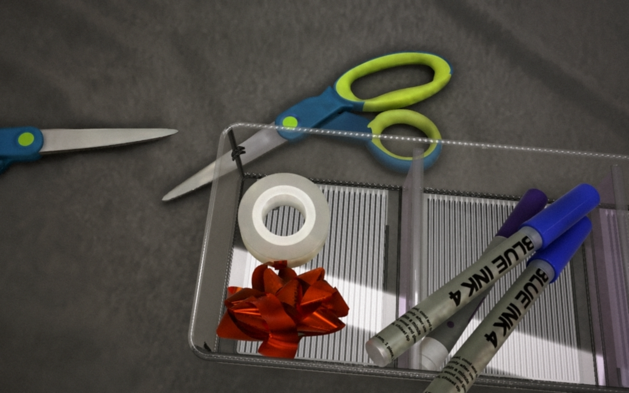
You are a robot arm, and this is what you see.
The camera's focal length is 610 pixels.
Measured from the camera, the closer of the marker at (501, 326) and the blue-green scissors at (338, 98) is the marker.
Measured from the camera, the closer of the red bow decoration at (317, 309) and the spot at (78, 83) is the red bow decoration at (317, 309).
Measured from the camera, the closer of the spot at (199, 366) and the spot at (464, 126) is the spot at (199, 366).
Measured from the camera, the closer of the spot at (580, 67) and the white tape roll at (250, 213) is the white tape roll at (250, 213).
